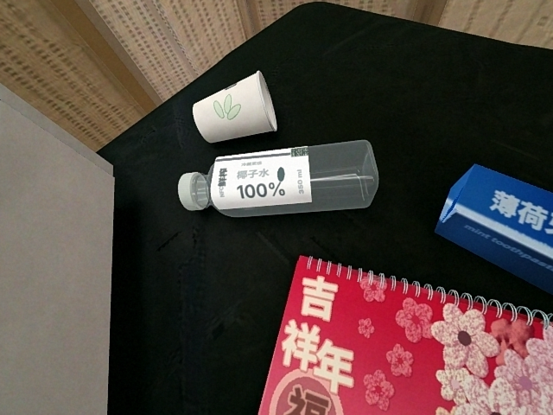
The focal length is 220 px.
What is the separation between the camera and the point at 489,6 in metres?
0.50

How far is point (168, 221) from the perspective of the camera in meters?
0.25

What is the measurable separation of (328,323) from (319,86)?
297 mm

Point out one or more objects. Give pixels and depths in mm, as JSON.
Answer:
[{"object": "blue toothpaste box", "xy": [515, 242], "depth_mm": 148}, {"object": "white paper cup", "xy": [251, 97], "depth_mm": 233}, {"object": "clear bottle", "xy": [231, 180], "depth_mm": 194}]

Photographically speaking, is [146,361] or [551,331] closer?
[551,331]

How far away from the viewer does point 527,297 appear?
16.1 cm

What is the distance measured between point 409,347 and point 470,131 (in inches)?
8.87

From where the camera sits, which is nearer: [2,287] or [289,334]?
[2,287]

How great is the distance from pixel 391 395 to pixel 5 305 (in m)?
0.23

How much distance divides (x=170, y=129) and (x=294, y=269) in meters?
0.28

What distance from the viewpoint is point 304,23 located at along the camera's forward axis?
1.278 ft

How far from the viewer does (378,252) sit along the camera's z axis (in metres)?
0.19

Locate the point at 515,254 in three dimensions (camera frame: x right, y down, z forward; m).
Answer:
(0.170, 0.033, 0.155)

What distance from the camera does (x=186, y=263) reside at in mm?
223

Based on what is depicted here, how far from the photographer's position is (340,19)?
37.4cm

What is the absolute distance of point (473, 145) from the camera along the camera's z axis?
8.81 inches

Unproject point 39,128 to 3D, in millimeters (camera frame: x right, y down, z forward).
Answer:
(-187, -62, 171)
